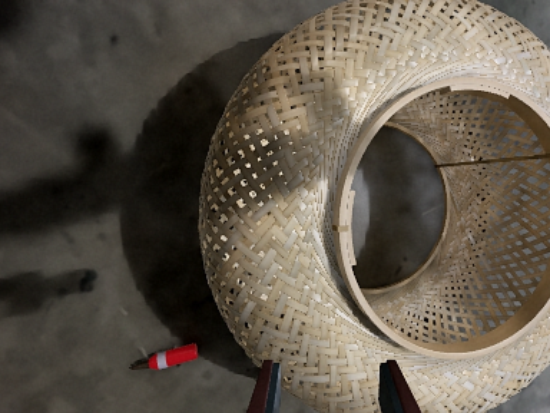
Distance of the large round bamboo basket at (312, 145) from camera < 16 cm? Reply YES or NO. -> NO
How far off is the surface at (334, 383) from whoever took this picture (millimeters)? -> 275 mm or so.
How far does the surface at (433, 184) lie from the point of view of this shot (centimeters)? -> Somewhere near 46.5 cm.
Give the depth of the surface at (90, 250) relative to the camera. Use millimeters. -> Looks like 405 mm.
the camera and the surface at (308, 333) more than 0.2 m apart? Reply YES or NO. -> YES
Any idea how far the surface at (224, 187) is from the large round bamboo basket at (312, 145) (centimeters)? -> Roughly 7.5 cm in a straight line.
